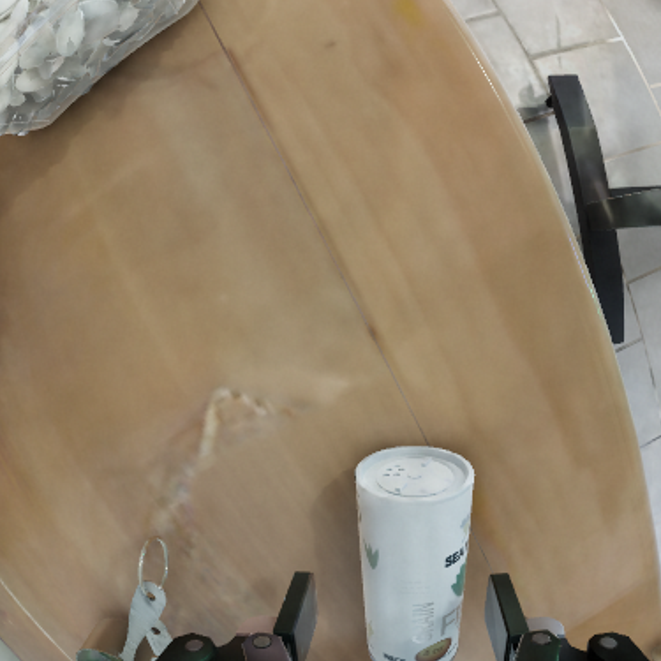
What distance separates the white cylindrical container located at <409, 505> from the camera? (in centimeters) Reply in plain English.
It's 12.3 cm away.
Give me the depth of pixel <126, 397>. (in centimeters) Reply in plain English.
Close to 17.5 cm.
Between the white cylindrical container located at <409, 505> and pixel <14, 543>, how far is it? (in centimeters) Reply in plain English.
It comes to 25.1 cm.
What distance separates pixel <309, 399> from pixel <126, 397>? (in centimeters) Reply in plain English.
8.1 cm
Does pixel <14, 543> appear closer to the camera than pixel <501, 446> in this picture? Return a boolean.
false
